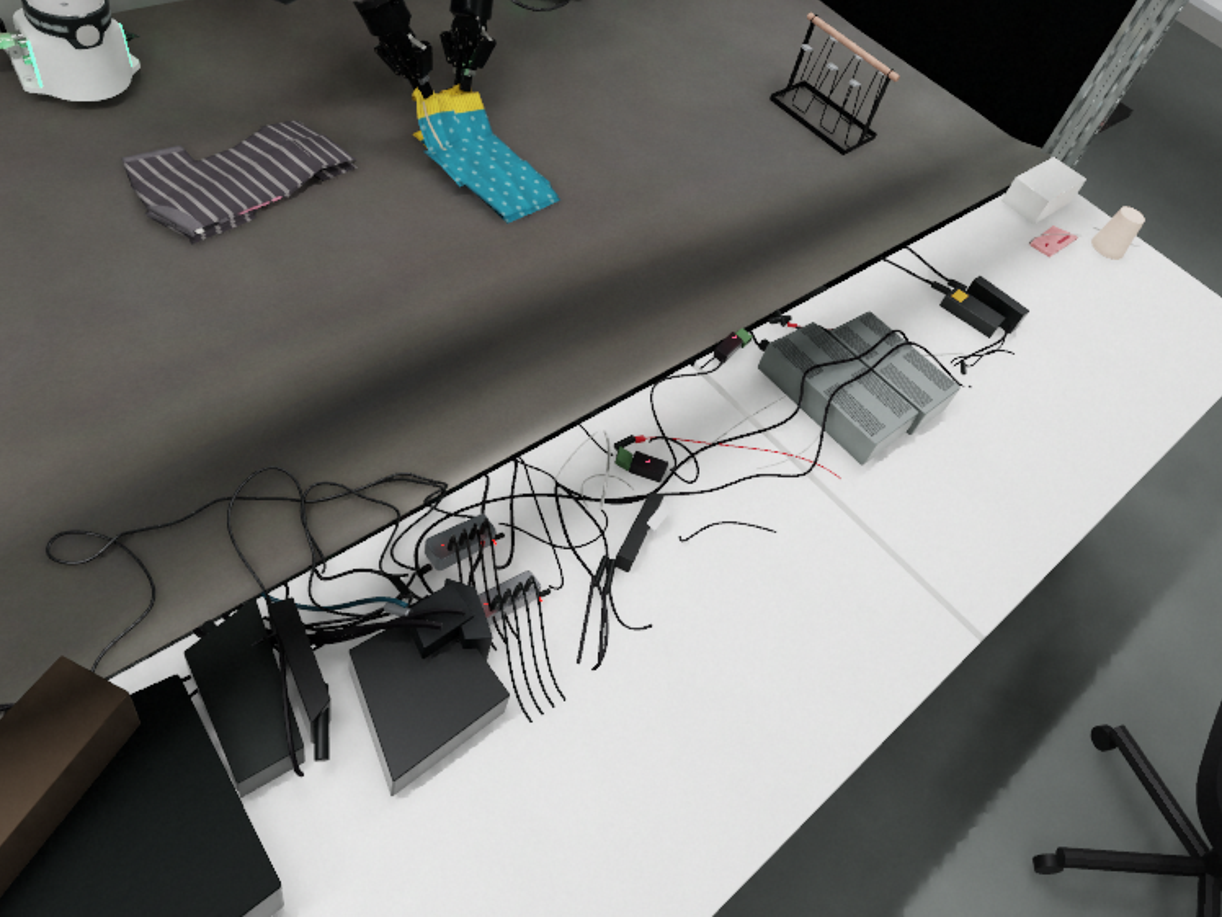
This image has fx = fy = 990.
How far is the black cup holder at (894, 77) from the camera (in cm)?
198.0
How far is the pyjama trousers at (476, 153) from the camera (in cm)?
169.5
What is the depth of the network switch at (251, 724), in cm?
111.6
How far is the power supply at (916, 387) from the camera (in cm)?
165.9
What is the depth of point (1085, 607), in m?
2.488
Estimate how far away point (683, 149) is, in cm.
198.8
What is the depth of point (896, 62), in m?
2.444
